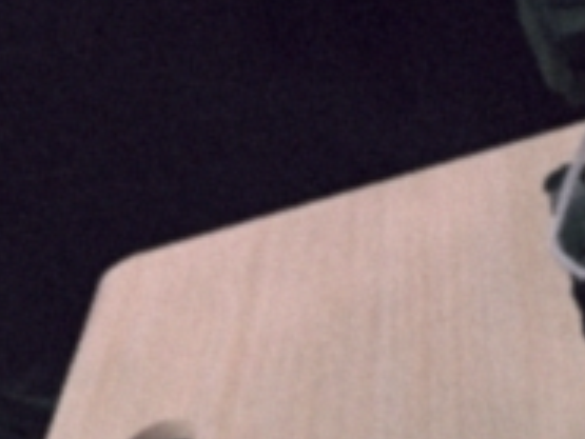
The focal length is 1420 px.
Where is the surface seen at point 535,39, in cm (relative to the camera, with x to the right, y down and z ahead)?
(7.0, -5.2, 41.9)

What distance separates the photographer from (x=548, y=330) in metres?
0.81

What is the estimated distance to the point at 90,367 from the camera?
0.96 m

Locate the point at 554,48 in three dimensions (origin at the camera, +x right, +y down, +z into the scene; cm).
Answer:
(7.3, -4.8, 40.3)

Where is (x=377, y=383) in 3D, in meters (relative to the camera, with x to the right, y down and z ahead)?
(0.049, 0.095, 0.827)

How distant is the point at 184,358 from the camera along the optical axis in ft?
3.05

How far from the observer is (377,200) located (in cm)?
101.5

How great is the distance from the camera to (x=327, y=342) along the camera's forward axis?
883mm

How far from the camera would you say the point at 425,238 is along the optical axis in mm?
946

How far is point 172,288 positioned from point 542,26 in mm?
640

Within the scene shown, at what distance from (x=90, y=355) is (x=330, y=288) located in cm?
17.7

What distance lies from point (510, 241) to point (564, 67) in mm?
503

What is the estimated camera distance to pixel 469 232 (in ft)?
3.06

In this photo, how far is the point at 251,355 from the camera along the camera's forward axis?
90.3cm

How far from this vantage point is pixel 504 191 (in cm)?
96.1
